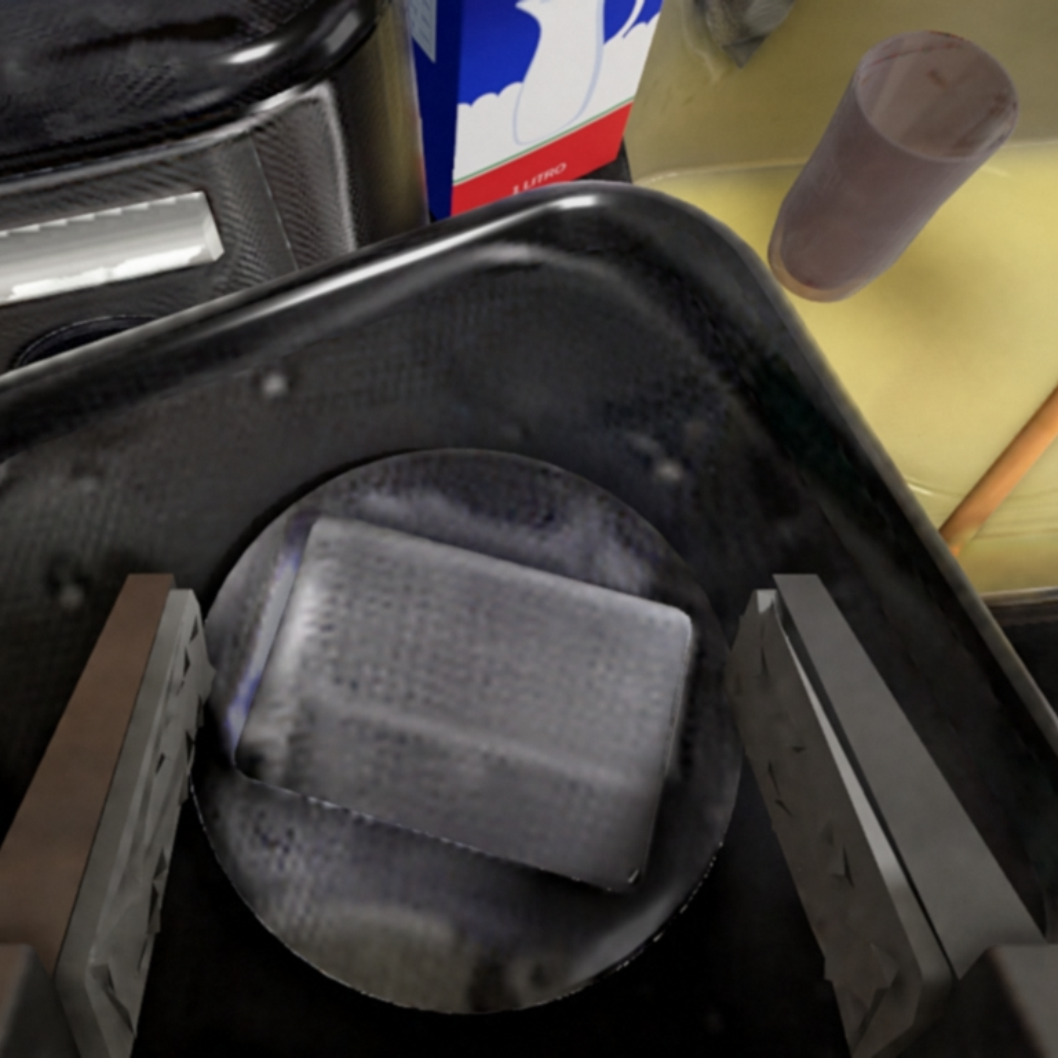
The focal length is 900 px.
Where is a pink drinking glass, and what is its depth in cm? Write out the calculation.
Position in the image: (948, 119)
Opposite edges: (830, 118), (934, 213)
Size in the image = sqrt((934 - 830)**2 + (213 - 118)**2) = 141 px
Real size ~ 6.5 cm
Distance = focal length * real size / size in the image = 900 * 6.5 / 141 = 41.5 cm
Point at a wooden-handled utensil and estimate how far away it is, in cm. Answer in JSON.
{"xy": [1028, 452], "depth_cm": 46.5}
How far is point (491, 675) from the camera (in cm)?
9.2
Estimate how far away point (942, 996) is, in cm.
6.1
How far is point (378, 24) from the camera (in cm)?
16.0
